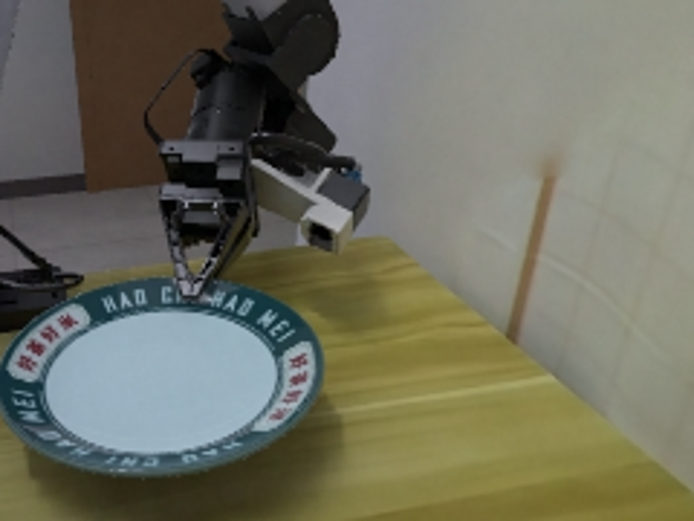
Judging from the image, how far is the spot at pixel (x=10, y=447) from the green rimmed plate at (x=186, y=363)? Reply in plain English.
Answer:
Just about 11.7 cm.
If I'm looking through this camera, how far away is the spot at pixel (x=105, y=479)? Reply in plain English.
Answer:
Depth: 33.2 cm.
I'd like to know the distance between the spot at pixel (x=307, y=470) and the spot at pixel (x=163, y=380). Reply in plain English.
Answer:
Approximately 9.7 cm.
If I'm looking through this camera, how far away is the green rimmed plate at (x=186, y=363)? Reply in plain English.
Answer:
Maybe 38.1 cm.
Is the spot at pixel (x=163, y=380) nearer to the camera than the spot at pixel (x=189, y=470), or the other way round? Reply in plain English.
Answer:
Going with the spot at pixel (x=189, y=470).
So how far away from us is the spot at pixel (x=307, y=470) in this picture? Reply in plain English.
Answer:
That's 36.5 cm.
